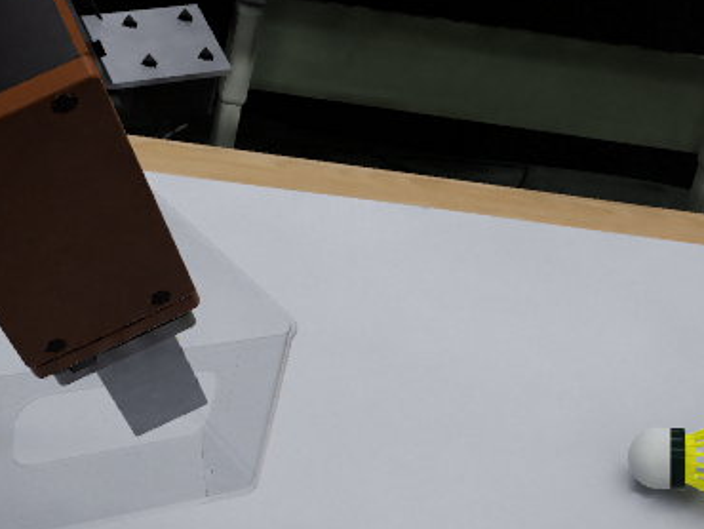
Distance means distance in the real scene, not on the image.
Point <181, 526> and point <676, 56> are 1.866 metres apart.
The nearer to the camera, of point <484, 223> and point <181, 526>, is point <181, 526>.
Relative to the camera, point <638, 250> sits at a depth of 0.914 metres.
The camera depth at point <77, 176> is 0.310 metres.
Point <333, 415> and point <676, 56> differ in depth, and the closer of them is point <333, 415>.
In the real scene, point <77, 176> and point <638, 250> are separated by 0.645 metres, point to point.
